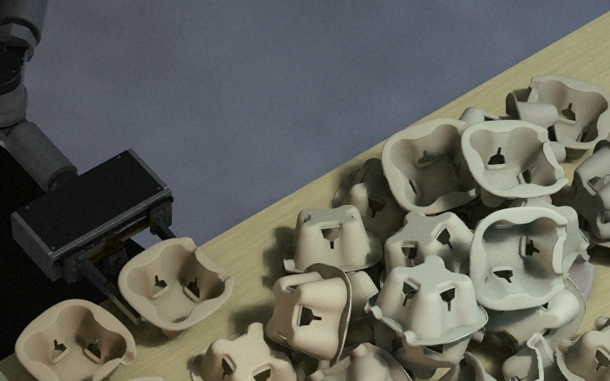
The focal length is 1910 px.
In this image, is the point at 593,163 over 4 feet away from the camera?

yes

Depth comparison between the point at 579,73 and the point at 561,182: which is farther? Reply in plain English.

My answer is the point at 579,73.

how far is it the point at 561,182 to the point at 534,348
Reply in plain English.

The distance is about 0.6 feet.

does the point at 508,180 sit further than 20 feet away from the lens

no

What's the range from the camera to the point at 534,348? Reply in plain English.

Close to 6.4 feet.

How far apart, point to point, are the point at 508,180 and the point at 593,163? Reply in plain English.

About 0.3 feet apart.

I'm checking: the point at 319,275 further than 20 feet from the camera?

no

